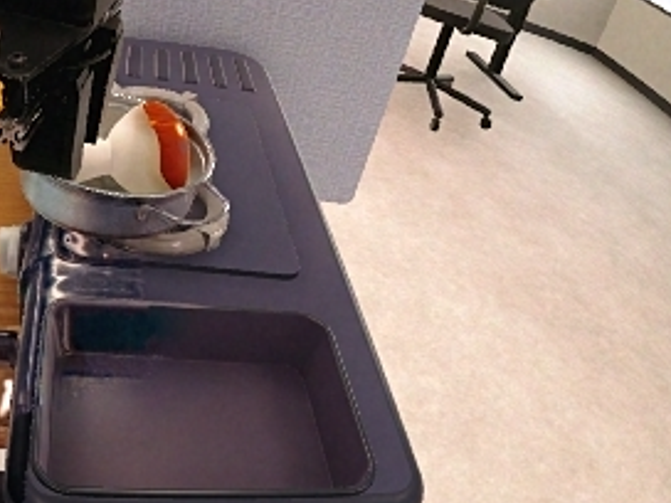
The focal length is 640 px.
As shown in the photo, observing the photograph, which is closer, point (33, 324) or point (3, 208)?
point (33, 324)

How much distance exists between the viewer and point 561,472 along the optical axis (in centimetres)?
127.1

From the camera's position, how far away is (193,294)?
292mm

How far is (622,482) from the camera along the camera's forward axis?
1300mm

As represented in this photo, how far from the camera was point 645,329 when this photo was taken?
187.1 centimetres

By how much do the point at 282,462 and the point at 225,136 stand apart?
0.767 ft

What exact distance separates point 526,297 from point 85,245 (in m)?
1.642

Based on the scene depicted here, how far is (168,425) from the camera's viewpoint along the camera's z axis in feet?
0.869

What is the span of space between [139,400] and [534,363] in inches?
55.98

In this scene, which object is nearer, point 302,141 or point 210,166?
point 210,166

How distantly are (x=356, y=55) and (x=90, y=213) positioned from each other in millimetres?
417

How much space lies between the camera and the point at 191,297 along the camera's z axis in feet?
0.952

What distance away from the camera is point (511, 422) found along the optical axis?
135.0cm

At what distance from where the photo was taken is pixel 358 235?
5.798 feet

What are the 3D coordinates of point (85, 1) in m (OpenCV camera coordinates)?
(-0.077, -0.081, 0.181)

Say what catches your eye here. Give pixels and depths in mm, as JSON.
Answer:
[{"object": "dark blue toy stove", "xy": [255, 459], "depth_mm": 266}]

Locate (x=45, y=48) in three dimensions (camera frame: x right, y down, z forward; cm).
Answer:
(-8.6, -6.3, 17.3)

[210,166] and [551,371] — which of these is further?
[551,371]
